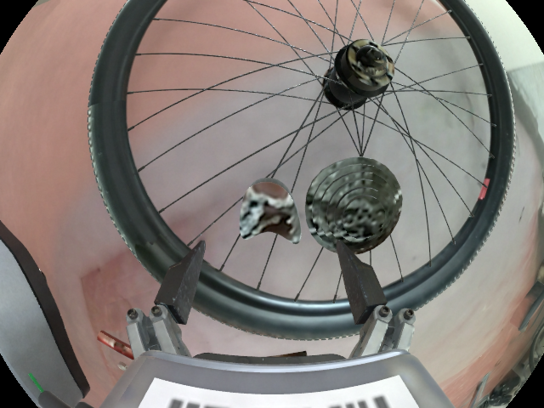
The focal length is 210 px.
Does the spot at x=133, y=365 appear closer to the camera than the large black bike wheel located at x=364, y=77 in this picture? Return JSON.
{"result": true}

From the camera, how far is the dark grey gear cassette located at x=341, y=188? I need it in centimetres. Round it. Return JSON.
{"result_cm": 20}

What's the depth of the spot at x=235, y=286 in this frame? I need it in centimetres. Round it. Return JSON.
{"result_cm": 26}

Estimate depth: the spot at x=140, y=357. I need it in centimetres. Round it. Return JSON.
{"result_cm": 2}

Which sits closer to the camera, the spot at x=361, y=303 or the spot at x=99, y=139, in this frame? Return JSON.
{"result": "spot at x=361, y=303"}

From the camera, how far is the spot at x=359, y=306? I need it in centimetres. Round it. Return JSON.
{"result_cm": 10}

